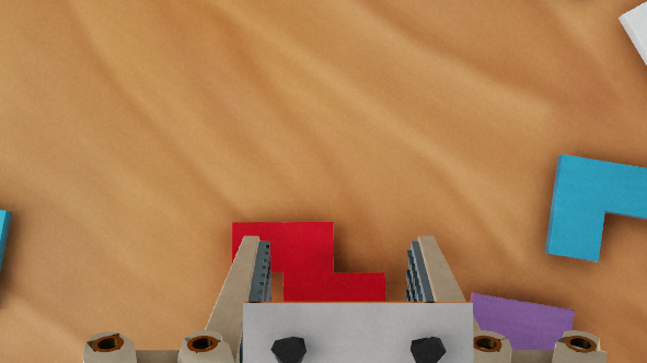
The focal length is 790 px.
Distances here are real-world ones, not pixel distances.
The segment joining pixel x=397, y=143 and pixel x=295, y=121 has a length of 3 centimetres.
The estimated distance from pixel x=423, y=184 to pixel x=164, y=278 is 8 centimetres.
Pixel x=616, y=113 and pixel x=272, y=261 sit about 11 centimetres from each other.
The estimated depth of pixel x=460, y=202 from the camera is 24 centimetres.
Pixel x=397, y=143 is at a depth of 24 centimetres.
In this image, the depth of pixel x=423, y=184 is roughly 24 centimetres.
From the lens, pixel x=272, y=261 is about 23 centimetres away.
